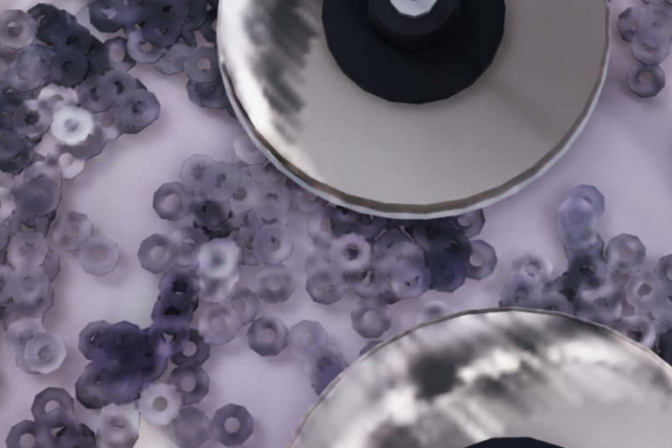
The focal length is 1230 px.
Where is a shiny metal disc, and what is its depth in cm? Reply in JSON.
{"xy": [347, 58], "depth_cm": 11.8}
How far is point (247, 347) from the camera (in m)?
0.120
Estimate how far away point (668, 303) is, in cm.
11.9
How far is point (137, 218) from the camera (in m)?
0.122
